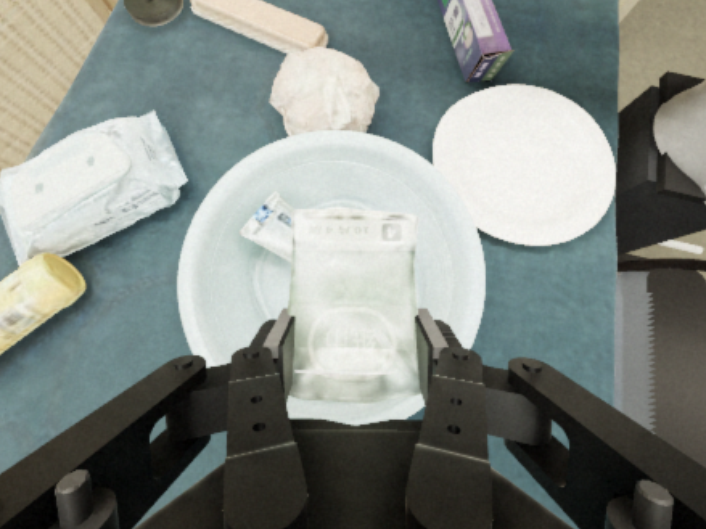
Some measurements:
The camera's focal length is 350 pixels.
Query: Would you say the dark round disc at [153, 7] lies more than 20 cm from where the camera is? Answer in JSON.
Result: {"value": true}
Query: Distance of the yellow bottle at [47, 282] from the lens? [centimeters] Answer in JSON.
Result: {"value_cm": 33.7}
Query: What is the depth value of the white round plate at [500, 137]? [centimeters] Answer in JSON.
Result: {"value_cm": 42.8}
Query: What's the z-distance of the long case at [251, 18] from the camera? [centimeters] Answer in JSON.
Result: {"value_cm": 43.3}
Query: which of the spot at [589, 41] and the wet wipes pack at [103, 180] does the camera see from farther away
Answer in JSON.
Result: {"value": "spot at [589, 41]"}
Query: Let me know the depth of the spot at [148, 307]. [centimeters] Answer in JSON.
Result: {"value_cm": 38.9}
